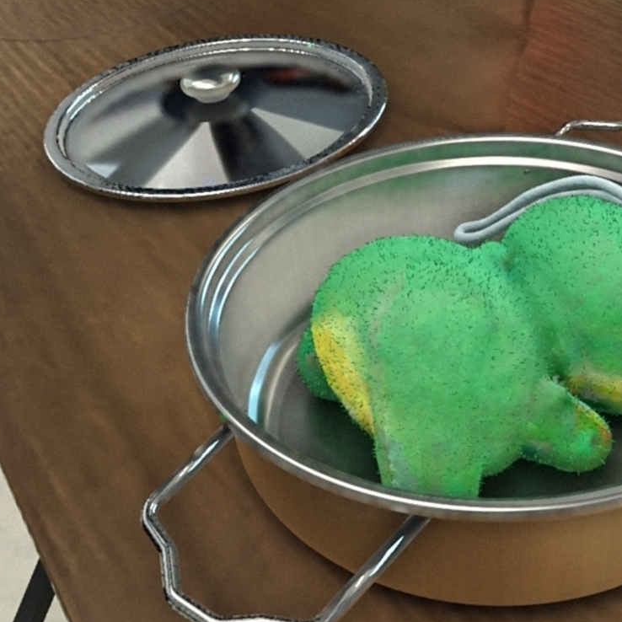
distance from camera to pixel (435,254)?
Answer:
16.4 cm
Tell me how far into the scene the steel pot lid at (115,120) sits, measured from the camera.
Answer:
28.9 cm
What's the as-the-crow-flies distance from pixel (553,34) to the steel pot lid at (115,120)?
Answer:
13.6 cm
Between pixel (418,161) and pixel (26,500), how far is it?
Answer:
9.9 cm
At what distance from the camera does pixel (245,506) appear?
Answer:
17.7 cm
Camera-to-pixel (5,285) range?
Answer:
23.9 cm
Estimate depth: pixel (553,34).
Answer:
31.4 cm
